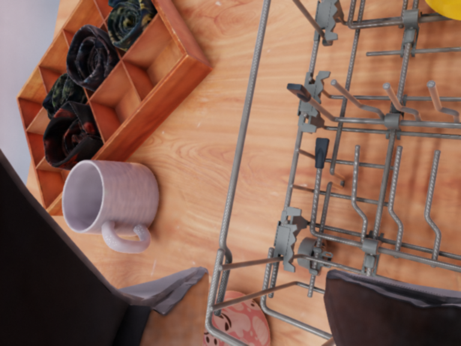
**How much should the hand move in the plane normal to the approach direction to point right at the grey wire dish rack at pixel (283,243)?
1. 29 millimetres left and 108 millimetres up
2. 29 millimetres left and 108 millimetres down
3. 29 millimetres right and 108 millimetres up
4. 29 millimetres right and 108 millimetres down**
4

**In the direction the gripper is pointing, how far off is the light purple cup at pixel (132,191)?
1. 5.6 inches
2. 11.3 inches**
2

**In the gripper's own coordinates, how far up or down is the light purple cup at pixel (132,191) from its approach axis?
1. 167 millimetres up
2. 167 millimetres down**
2

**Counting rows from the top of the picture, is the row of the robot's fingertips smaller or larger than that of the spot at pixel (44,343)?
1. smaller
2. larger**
1

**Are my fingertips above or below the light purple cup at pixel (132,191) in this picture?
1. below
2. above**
1

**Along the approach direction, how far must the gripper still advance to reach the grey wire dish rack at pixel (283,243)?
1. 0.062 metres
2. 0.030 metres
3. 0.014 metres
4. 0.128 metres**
4

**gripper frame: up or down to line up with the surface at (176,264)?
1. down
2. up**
1

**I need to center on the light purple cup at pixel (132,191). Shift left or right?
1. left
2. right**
1

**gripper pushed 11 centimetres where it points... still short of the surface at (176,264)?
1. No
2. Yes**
2

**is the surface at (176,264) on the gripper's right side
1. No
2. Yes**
1

